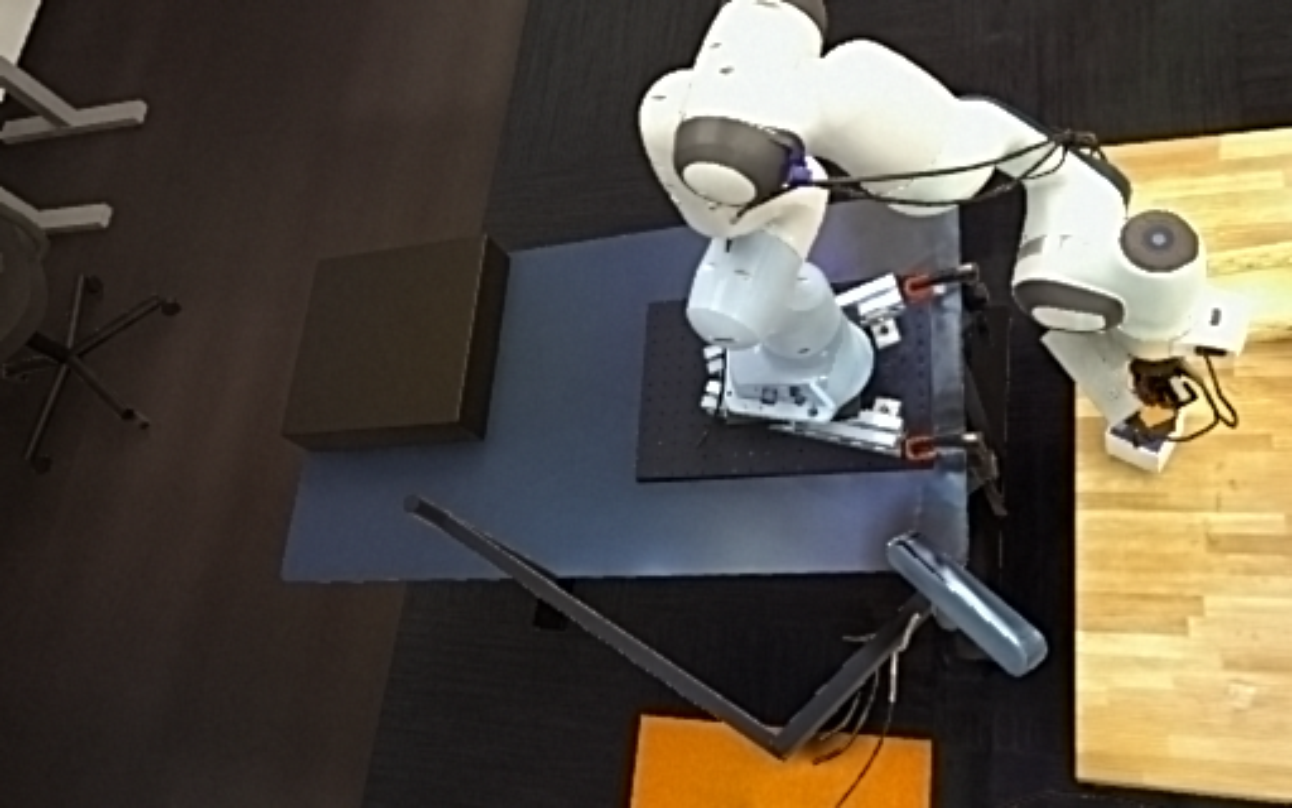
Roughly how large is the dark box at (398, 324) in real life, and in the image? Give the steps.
True size ≈ 36.3 cm
Edge pixels: (381, 448), (410, 245)
Size in the image = √((410 - 381)² + (448 - 245)²) = 205 px
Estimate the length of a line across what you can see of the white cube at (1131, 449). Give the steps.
True size ≈ 8.0 cm
Edge pixels: (1105, 443), (1168, 458)
Size in the image = √((1168 - 1105)² + (458 - 443)²) = 65 px
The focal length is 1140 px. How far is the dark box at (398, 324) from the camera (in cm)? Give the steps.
Distance = focal length × true size / size in the image = 1140 × 36.3 / 205 = 201.9 cm
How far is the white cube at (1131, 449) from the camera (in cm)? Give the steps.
Distance = focal length × true size / size in the image = 1140 × 8.0 / 65 = 140.3 cm
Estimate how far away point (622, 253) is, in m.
1.936
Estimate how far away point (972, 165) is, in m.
1.013
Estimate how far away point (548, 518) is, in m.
1.793
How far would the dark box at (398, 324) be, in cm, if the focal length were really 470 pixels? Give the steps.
Distance = focal length × true size / size in the image = 470 × 36.3 / 205 = 83.2 cm
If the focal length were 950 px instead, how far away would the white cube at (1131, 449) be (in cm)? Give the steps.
Distance = focal length × true size / size in the image = 950 × 8.0 / 65 = 116.9 cm
